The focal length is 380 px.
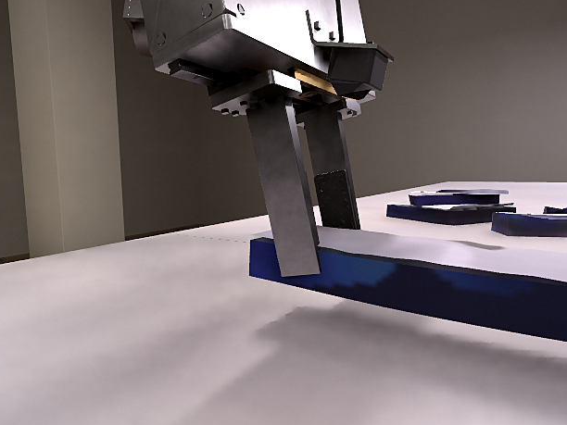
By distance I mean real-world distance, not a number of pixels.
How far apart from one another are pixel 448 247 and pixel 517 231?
15.08 inches

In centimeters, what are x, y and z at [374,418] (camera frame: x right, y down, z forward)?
(3.3, 7.4, 13.7)

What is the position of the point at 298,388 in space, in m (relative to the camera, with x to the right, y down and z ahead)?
(0.006, 0.072, 0.157)

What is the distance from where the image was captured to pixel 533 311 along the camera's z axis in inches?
5.64

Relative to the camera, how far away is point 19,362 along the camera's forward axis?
0.181 metres

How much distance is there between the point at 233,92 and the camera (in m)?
0.179

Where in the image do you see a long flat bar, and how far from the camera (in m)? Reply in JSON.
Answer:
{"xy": [514, 292], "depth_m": 0.146}

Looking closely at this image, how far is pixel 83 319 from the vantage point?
0.763 ft

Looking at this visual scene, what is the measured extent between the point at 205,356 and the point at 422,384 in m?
0.099

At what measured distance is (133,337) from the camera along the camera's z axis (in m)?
0.207

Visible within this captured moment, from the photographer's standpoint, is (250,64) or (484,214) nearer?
(250,64)

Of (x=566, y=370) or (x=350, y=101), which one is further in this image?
(x=350, y=101)

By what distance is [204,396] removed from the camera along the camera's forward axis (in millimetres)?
152

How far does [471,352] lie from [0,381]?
0.212m

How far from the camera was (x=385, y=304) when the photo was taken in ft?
0.564

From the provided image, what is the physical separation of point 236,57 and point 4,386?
0.170 m

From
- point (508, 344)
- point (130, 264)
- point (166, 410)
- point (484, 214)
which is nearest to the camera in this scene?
point (166, 410)

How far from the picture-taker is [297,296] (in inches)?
10.62
